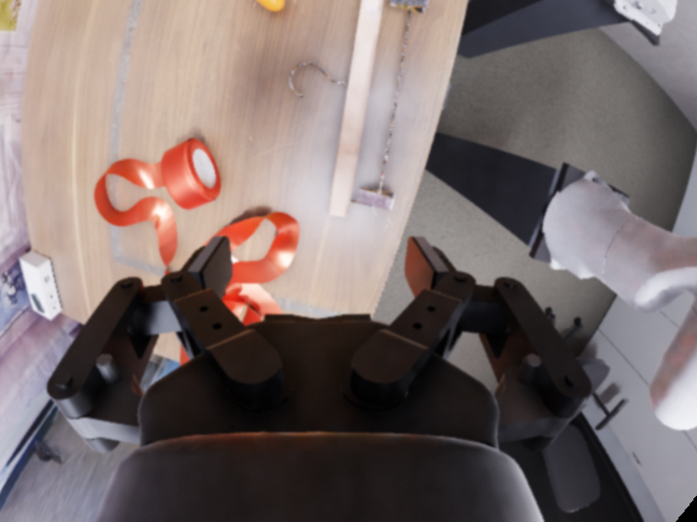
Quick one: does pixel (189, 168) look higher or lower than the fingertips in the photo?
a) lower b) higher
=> b
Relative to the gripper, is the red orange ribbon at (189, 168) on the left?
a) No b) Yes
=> b
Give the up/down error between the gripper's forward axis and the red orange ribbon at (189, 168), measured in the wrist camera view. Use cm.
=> 0.8 cm up.
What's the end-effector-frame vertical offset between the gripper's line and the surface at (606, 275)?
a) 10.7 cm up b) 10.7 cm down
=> b
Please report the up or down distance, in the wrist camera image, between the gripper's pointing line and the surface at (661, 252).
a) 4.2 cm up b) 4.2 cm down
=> b
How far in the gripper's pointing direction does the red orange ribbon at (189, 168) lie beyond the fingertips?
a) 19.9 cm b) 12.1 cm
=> a
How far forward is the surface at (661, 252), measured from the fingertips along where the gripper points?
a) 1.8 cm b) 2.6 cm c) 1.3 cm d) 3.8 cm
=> d
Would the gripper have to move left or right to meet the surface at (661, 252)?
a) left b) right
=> b
